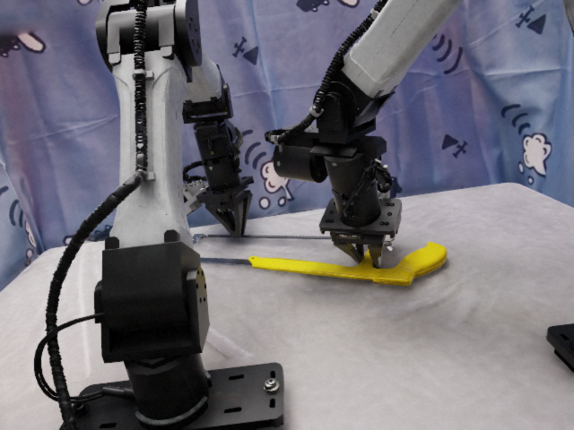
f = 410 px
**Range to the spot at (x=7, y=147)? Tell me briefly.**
The spot at (x=7, y=147) sits about 0.815 m away.

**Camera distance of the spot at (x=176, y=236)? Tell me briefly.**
Depth: 0.344 m.

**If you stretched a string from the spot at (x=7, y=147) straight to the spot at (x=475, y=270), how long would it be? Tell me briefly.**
Roughly 0.874 m.

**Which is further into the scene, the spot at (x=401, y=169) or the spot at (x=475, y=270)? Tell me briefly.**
The spot at (x=401, y=169), I'd say.

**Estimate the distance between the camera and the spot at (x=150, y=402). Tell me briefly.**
Roughly 0.342 m.

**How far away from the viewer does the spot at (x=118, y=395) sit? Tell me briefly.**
Looks like 0.379 m.

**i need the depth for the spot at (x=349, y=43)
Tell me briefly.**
Roughly 0.432 m from the viewpoint.

